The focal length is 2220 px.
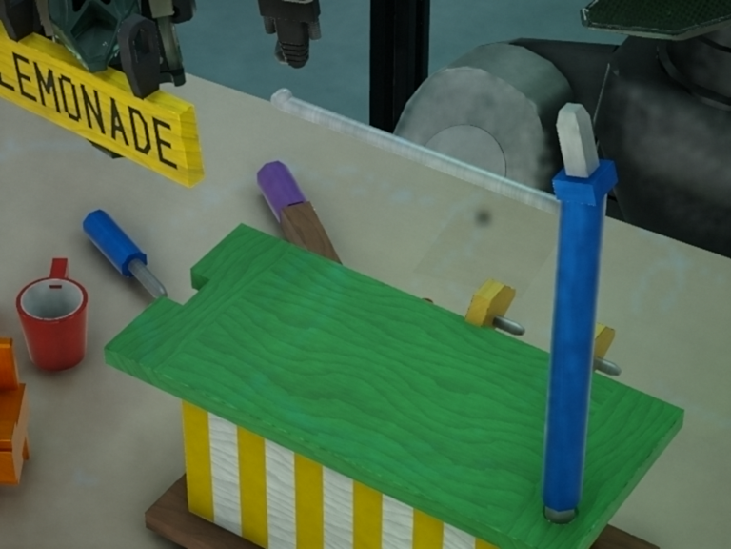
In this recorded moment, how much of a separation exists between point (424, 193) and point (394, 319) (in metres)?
0.19

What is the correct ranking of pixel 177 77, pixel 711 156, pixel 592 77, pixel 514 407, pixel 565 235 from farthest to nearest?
pixel 592 77
pixel 711 156
pixel 177 77
pixel 514 407
pixel 565 235

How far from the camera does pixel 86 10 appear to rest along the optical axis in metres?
0.71

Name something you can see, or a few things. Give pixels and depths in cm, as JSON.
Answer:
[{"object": "mug", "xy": [49, 349], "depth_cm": 86.3}, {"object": "sign", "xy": [36, 81], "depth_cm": 73.2}, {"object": "pin", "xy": [121, 251], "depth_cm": 91.2}, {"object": "pole", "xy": [585, 228], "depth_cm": 62.3}, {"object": "purple brown bar", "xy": [310, 231], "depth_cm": 92.0}]

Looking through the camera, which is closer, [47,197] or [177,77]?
[177,77]

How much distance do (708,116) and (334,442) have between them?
411mm

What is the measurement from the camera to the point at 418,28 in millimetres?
1955

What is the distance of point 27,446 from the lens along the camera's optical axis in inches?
32.66

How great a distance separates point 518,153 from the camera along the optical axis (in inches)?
44.76

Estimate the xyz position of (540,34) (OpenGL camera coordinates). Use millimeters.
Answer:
(192, 263, -2436)

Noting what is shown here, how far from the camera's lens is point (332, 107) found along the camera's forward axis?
7.649 feet

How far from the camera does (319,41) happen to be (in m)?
2.42

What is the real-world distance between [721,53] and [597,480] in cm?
39.8

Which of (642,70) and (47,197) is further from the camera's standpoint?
(642,70)

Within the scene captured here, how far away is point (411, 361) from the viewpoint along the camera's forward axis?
759mm

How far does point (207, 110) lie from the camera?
39.66 inches

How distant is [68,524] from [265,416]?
0.372 feet

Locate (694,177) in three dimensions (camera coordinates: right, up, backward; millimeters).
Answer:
(161, 47, -1089)
